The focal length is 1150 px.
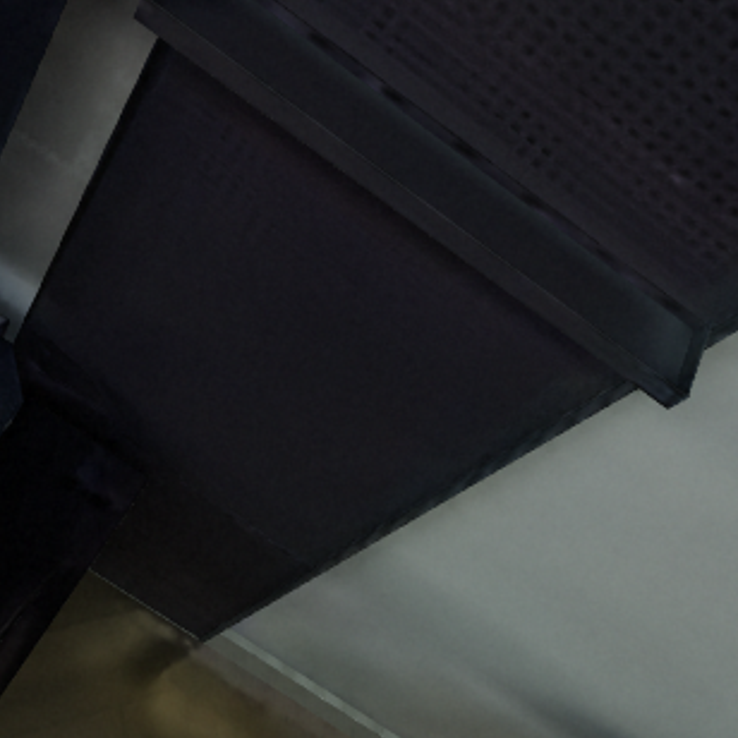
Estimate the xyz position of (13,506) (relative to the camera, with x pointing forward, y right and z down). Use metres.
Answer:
(0.915, -0.263, 0.099)

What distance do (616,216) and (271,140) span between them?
0.191 meters

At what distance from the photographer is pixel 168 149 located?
2.154 feet

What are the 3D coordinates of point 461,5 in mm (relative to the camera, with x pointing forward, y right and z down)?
(481, 40, -157)

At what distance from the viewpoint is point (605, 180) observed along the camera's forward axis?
1.715ft

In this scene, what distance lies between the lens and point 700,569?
781 millimetres

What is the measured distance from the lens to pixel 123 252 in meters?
0.765

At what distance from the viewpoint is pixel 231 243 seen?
70.1 centimetres

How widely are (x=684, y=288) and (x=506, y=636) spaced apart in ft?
1.705

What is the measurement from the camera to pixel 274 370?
796mm

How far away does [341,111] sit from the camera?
0.531m

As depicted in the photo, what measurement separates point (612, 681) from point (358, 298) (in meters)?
0.469

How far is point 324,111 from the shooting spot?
527 mm

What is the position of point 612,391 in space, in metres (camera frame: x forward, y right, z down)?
(0.643, 0.137, 0.012)

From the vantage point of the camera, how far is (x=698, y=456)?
68.4 cm
